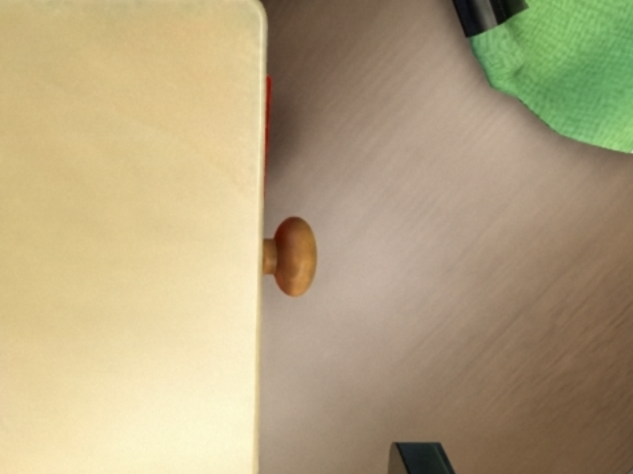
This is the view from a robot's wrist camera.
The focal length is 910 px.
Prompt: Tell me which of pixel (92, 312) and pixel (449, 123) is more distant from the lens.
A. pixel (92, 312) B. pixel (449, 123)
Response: B. pixel (449, 123)

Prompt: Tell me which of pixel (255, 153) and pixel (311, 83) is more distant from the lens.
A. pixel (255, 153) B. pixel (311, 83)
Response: B. pixel (311, 83)

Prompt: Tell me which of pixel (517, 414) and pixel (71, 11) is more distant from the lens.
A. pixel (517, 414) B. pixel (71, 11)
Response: A. pixel (517, 414)

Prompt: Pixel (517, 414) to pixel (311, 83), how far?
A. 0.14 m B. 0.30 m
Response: A. 0.14 m

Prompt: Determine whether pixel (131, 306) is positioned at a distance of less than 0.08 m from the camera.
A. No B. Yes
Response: A. No

